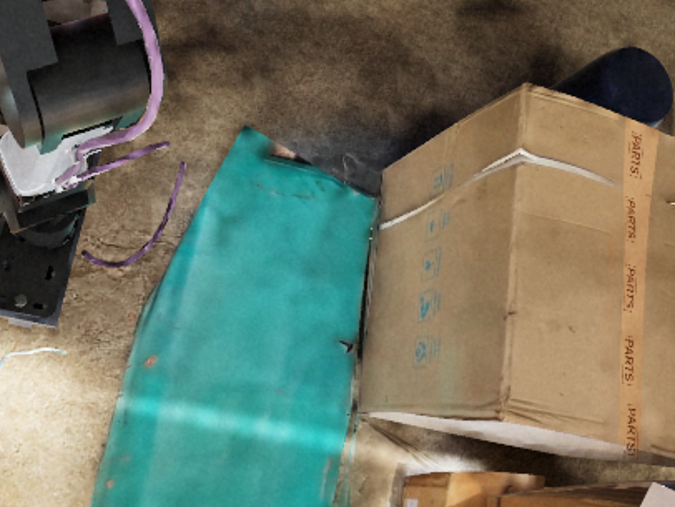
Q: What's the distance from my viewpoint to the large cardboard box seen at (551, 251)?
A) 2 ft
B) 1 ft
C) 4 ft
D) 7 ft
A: C) 4 ft
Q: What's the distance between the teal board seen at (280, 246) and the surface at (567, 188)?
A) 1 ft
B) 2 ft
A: B) 2 ft
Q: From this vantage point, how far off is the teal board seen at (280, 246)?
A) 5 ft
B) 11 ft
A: A) 5 ft
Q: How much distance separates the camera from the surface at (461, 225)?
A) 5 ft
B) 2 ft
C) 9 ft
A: A) 5 ft
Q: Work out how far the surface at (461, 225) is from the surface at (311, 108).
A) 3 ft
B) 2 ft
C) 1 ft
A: B) 2 ft
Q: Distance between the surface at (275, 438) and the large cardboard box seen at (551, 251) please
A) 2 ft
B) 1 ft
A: A) 2 ft
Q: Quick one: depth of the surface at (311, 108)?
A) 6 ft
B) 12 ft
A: A) 6 ft
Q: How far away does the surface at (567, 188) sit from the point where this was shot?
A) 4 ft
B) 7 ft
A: A) 4 ft
